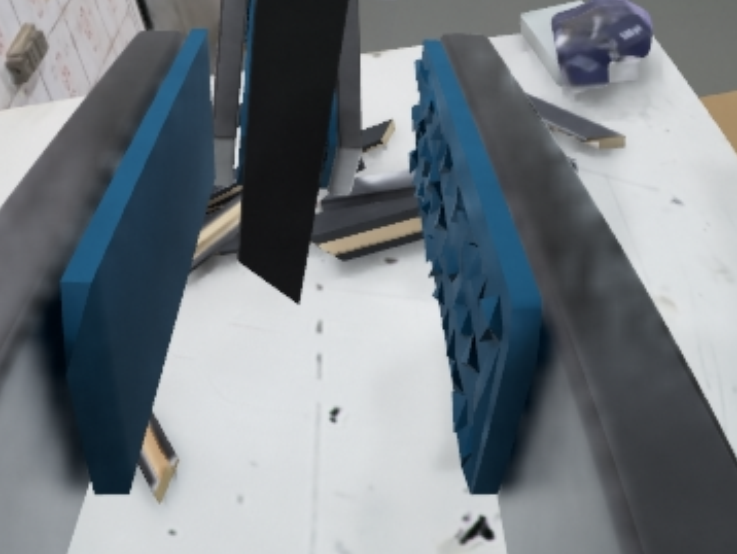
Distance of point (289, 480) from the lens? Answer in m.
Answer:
approximately 0.374 metres
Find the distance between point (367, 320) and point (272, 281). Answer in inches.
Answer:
approximately 8.7 inches
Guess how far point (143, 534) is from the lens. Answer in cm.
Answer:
approximately 35.8 centimetres
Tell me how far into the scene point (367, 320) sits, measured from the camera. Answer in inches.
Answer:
approximately 17.4 inches
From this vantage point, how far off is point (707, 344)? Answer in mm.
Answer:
approximately 395 millimetres
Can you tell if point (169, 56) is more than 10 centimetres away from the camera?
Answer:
no
